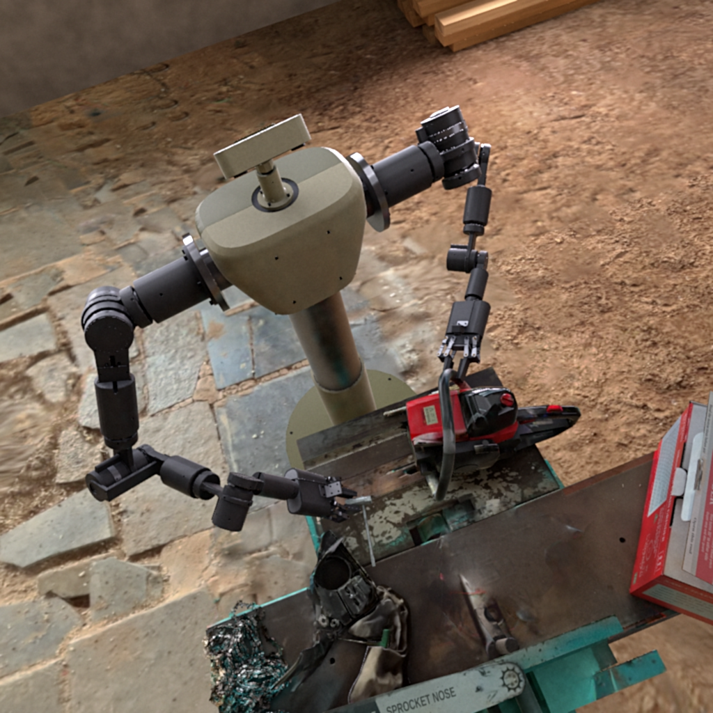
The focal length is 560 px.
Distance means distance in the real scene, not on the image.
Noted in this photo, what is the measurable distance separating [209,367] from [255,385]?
280mm

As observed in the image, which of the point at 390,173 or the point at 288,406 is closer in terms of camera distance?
the point at 390,173

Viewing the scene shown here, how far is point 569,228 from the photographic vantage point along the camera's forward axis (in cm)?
295.0

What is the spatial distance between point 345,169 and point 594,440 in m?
1.805

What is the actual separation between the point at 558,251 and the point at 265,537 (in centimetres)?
200.3

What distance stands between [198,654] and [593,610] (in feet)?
5.072

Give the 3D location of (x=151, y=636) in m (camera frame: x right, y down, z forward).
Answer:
(-0.800, 1.091, 2.185)

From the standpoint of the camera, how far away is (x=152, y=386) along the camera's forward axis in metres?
2.846

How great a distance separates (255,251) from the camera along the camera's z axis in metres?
0.999

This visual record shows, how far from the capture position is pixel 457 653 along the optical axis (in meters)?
1.216

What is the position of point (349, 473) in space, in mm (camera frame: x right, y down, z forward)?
(-17, 306, 1458)

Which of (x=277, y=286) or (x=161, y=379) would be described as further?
(x=161, y=379)

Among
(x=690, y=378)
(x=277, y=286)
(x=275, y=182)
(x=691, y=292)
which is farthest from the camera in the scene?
(x=691, y=292)

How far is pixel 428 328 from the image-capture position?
2761 millimetres

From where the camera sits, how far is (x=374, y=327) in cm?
281.1

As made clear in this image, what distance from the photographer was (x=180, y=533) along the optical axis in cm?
241.9

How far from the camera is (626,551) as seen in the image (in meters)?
1.270
